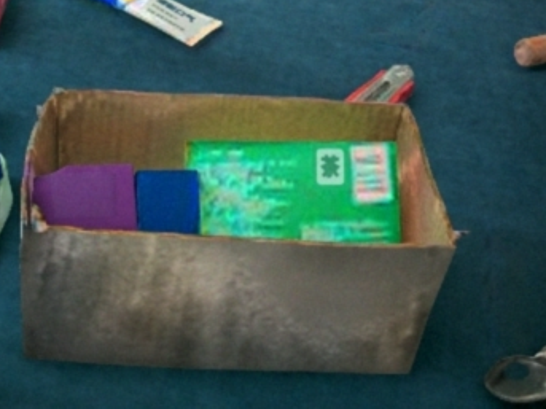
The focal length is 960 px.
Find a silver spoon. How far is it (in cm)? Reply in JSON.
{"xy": [535, 387], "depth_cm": 62.7}
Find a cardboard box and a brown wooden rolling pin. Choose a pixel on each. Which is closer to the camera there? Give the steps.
Cardboard box: pixel (303, 306), depth ≈ 59.3 cm
Brown wooden rolling pin: pixel (535, 54), depth ≈ 92.2 cm
Compare the depths: 59.3 < 92.2
Closer to the camera: cardboard box
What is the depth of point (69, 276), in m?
0.577
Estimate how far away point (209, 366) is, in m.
0.626
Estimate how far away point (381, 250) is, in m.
0.561
